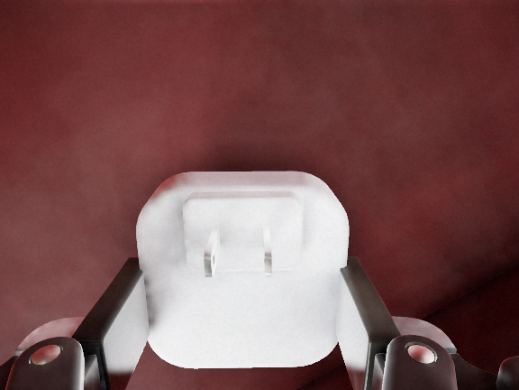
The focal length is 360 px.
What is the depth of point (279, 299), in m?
0.10
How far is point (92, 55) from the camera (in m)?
0.13
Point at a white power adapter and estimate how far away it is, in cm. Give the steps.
Pixel: (199, 239)
Edges: (140, 269), (339, 269)
Apparent size = 339 - 140 = 199 px
Physical size ≈ 5.6 cm
Distance from the camera = focal length × physical size / apparent size = 360 × 5.6 / 199 = 10.1 cm
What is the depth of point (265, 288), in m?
0.10
